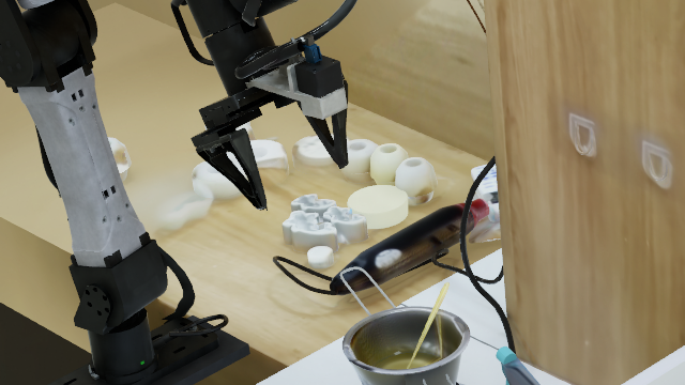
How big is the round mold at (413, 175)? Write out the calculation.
Physical size ≈ 5.4 cm
Edges: (409, 158), (422, 204)
Apparent size = sqrt((422 - 409)^2 + (204 - 158)^2) = 48 px
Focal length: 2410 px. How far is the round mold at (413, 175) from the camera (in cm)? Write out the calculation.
Depth = focal length * physical size / apparent size = 2410 * 5.4 / 48 = 271.1 cm
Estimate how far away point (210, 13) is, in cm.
211.3
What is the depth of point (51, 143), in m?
2.334
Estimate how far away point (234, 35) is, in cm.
211.2
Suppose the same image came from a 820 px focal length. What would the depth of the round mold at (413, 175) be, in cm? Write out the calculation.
Depth = focal length * physical size / apparent size = 820 * 5.4 / 48 = 92.2 cm
